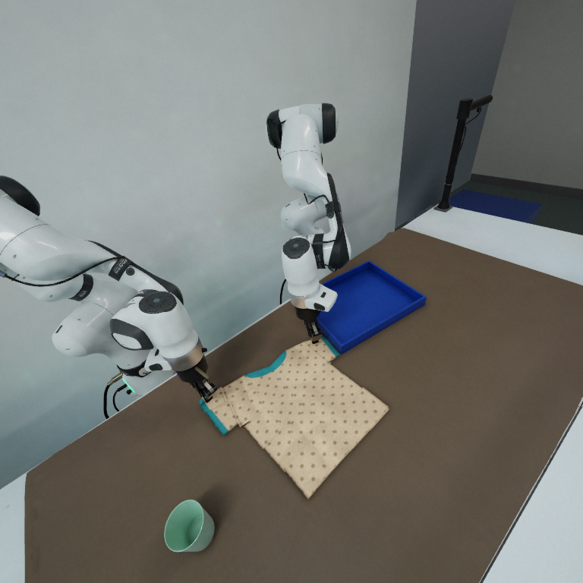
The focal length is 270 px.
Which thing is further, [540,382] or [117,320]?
[540,382]

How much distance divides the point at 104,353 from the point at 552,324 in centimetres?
132.3

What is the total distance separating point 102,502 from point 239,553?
360mm

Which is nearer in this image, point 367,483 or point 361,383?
point 367,483

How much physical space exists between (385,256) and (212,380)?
85.5cm

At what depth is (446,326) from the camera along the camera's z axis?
863 mm

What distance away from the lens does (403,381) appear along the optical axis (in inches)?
29.50

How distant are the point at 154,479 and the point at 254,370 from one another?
1.174ft

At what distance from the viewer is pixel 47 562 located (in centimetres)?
57.5

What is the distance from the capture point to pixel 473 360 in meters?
0.762

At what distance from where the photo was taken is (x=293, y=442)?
669mm

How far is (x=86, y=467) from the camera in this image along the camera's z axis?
2.330 ft

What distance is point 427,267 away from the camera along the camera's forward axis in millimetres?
1092

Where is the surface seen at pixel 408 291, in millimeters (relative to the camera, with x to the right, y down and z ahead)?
(422, 1, 977)

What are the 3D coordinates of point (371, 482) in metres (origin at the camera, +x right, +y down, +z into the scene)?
(0.174, 0.414, 0.589)

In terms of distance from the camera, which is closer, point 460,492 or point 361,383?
point 460,492

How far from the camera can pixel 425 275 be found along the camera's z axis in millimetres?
1060

